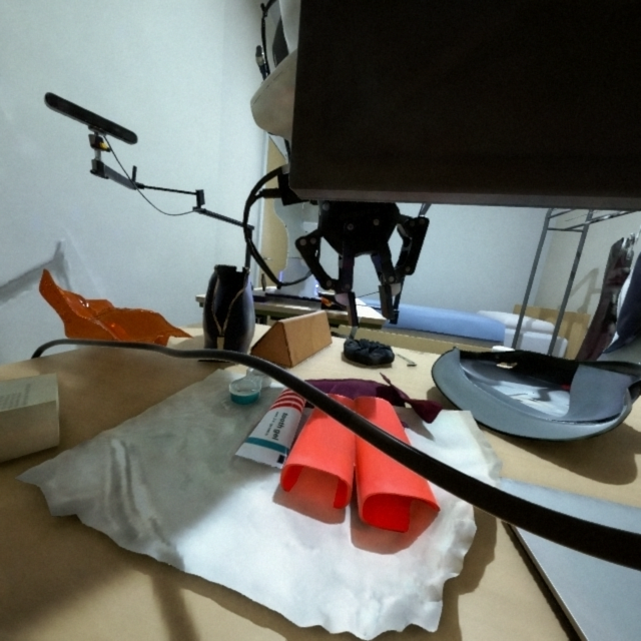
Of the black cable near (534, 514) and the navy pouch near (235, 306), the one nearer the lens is the black cable.
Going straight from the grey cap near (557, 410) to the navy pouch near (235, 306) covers 412 millimeters.
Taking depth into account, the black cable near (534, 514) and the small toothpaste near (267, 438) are 149 millimeters apart.
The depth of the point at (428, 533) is 112 millimeters.
